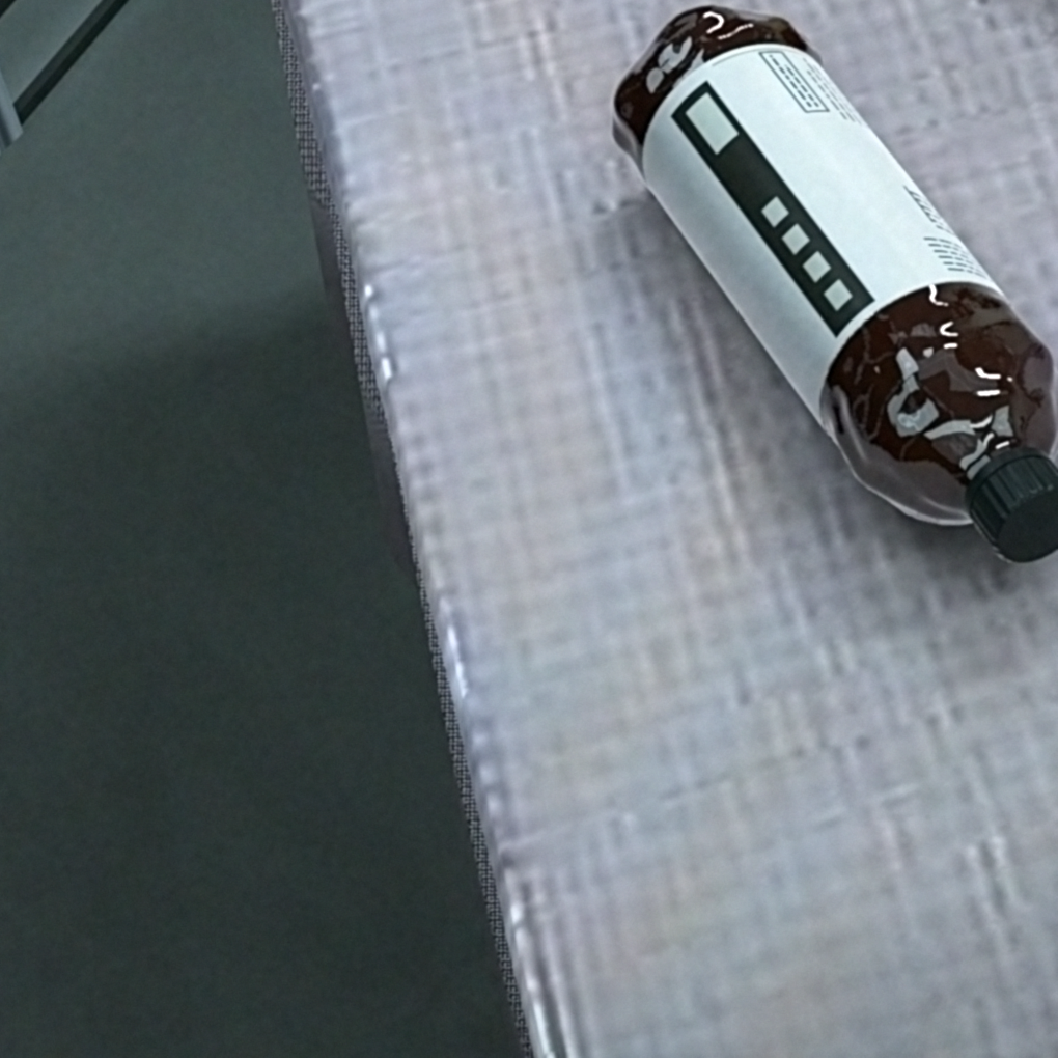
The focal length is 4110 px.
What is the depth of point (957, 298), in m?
1.02
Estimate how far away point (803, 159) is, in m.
1.06
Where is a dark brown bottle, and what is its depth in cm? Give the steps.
Pixel: (842, 286)
Edge pixels: (750, 326), (922, 193)
Apparent size = √((922 - 750)² + (326 - 193)²) = 217 px
True size ≈ 5.6 cm
Depth = focal length · true size / apparent size = 4110 · 5.6 / 217 = 106.1 cm
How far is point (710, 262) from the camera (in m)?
1.08
